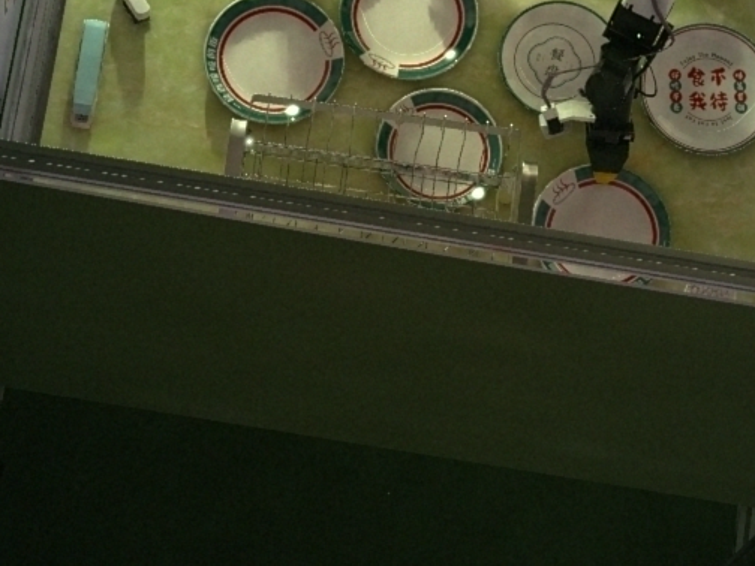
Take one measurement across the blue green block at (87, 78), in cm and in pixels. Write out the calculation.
True span ~ 15.3 cm
Edges: (80, 127), (97, 19)
Span in the image = sqrt((97 - 80)**2 + (127 - 19)**2) = 109 px
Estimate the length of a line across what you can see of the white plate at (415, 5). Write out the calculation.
True span ~ 20.1 cm
Edges: (338, 13), (477, 13)
Span in the image = 477 - 338 = 139 px
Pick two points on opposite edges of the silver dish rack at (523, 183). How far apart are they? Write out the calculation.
True span ~ 40.2 cm
Edges: (229, 128), (537, 177)
Span in the image = sqrt((537 - 229)**2 + (177 - 128)**2) = 312 px
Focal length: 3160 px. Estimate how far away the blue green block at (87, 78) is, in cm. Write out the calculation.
Distance = focal length * true span / span in the image = 3160 * 15.3 / 109 = 443.6 cm
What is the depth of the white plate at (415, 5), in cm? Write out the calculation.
Distance = focal length * true span / span in the image = 3160 * 20.1 / 139 = 456.9 cm
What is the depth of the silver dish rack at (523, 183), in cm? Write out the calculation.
Distance = focal length * true span / span in the image = 3160 * 40.2 / 312 = 407.2 cm
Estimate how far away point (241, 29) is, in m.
4.52
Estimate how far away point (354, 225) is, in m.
3.44
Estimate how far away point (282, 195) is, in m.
3.43
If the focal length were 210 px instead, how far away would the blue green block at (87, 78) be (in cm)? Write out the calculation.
Distance = focal length * true span / span in the image = 210 * 15.3 / 109 = 29.5 cm
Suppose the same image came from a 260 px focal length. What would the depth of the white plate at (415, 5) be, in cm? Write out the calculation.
Distance = focal length * true span / span in the image = 260 * 20.1 / 139 = 37.6 cm
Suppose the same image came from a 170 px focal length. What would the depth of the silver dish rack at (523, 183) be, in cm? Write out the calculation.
Distance = focal length * true span / span in the image = 170 * 40.2 / 312 = 21.9 cm
